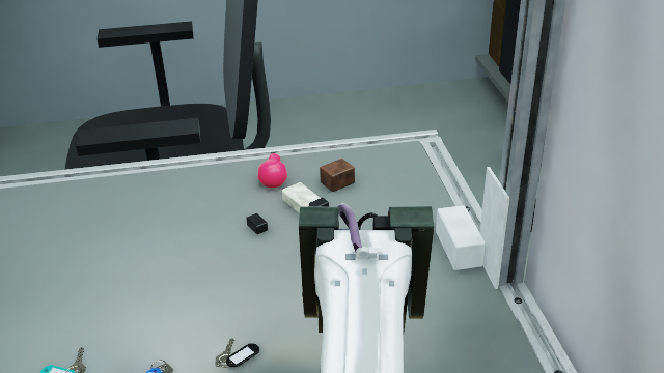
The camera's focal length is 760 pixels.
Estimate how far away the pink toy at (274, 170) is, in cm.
129.2
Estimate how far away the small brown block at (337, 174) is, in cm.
137.2
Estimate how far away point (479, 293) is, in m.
1.11
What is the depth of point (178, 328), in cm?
106.7
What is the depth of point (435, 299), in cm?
110.3
